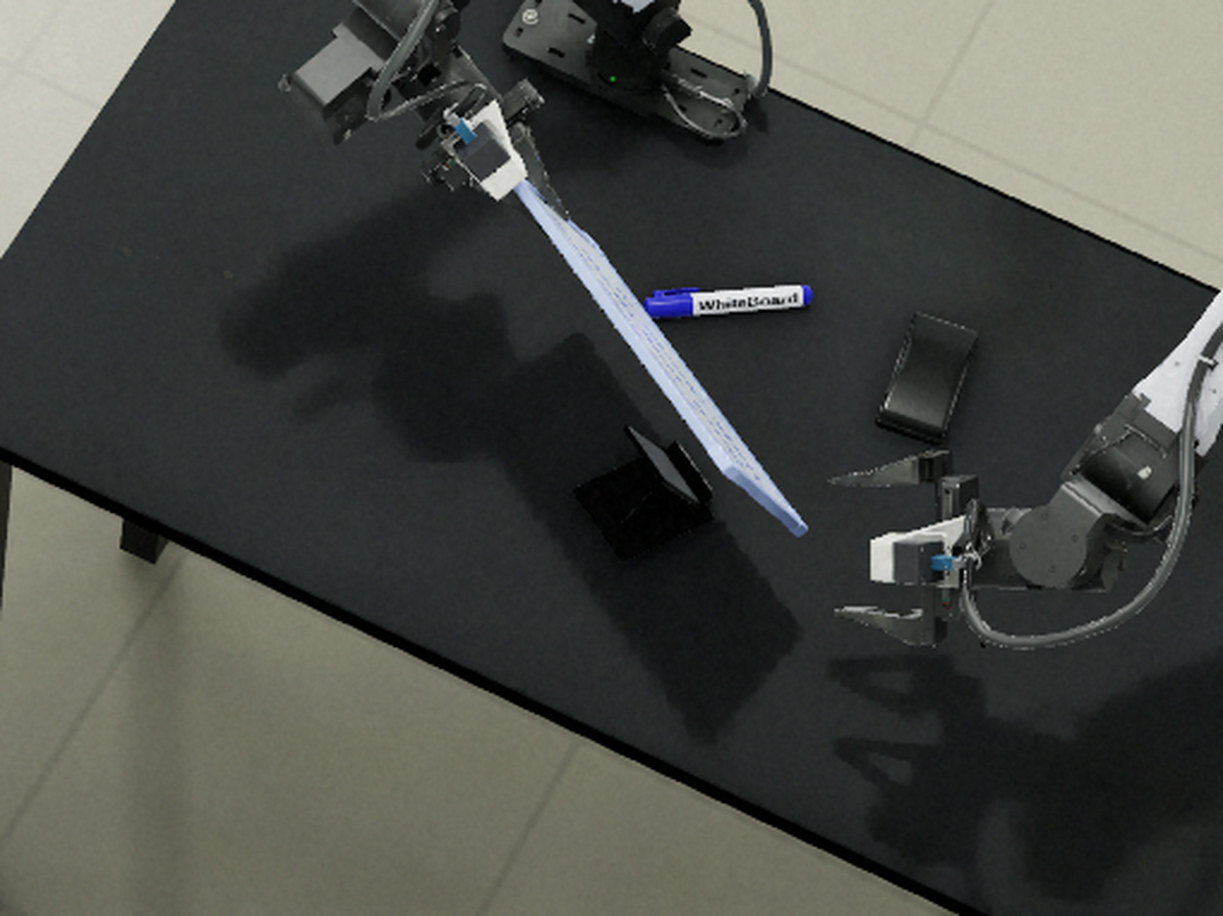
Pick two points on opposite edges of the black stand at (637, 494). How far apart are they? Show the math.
Actual size ≈ 9.4 cm
Endpoints: (594, 524), (690, 458)
Size in pixels = √((690 - 594)² + (524 - 458)²) = 116 px
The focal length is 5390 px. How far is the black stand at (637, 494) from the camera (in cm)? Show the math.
Distance = focal length × actual size / size in pixels = 5390 × 9.4 / 116 = 436.8 cm
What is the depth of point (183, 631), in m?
4.877
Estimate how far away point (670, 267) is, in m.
4.284
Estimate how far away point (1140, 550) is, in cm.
418.2
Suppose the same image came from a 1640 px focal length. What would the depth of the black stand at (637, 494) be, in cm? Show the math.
Distance = focal length × actual size / size in pixels = 1640 × 9.4 / 116 = 132.9 cm
